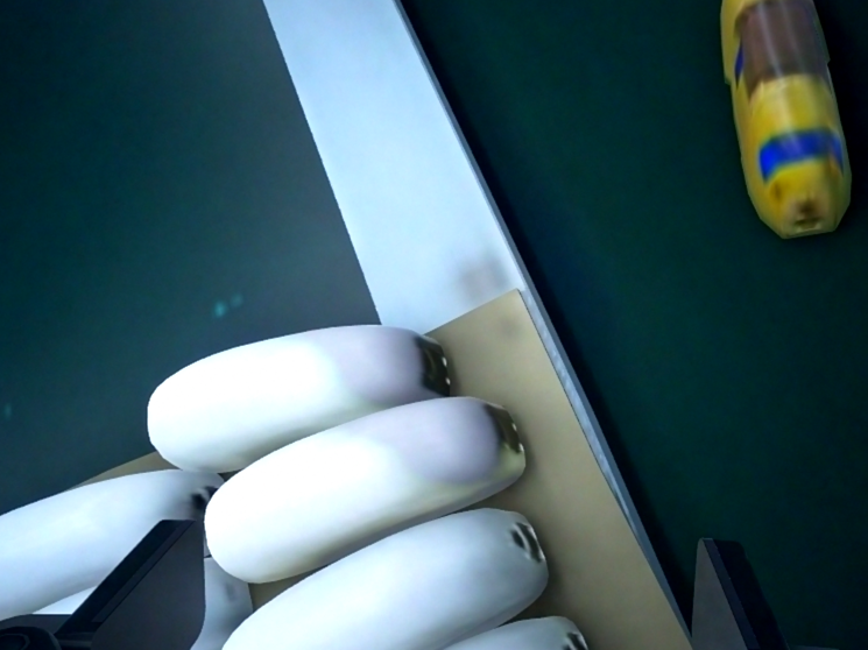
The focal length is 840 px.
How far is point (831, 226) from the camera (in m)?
0.251
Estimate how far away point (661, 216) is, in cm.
27.5
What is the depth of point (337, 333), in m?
0.236
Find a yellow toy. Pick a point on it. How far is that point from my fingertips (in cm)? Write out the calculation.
Where the fingertips would meet: pixel (455, 543), depth ≈ 16.3 cm
Yellow toy: pixel (774, 35), depth ≈ 23.8 cm
Forward = object depth - fingertip depth = 23.8 - 16.3 = 7.5 cm
Right of the fingertips ≈ 8.6 cm
Down from the fingertips ≈ -12.0 cm
Straight-line distance = √(forward² + right² + down²) = √(7.5² + 8.6² + (-12.0)²) = 16.6 cm
